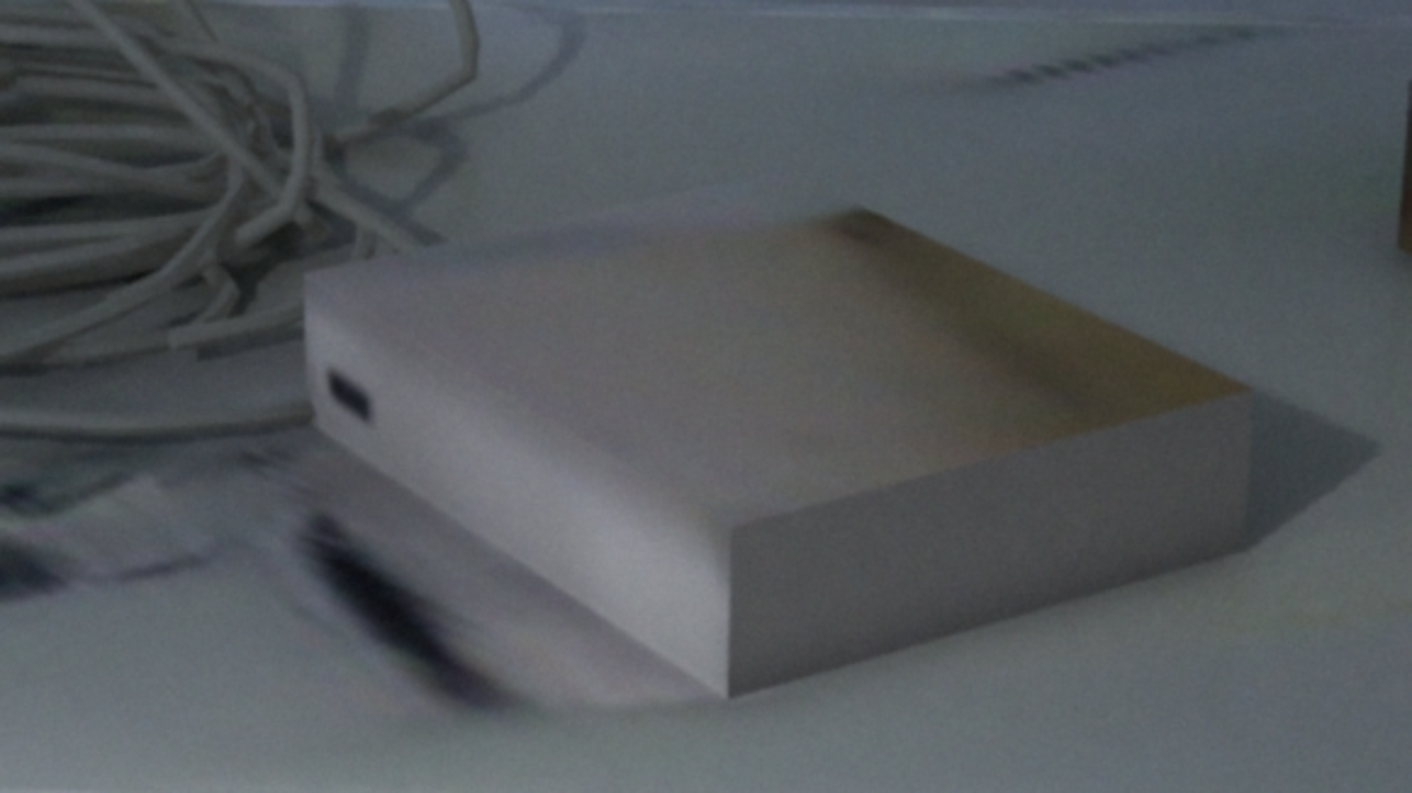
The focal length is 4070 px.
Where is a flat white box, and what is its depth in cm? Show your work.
Position in the image: (646, 368)
Endpoints: (433, 503), (1163, 347)
Size in pixels = sqrt((1163 - 433)^2 + (503 - 347)^2) = 746 px
True size ≈ 11.4 cm
Depth = focal length * true size / size in pixels = 4070 * 11.4 / 746 = 62.2 cm
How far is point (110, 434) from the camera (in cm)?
65.3
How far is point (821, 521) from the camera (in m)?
0.57
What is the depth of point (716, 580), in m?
0.57
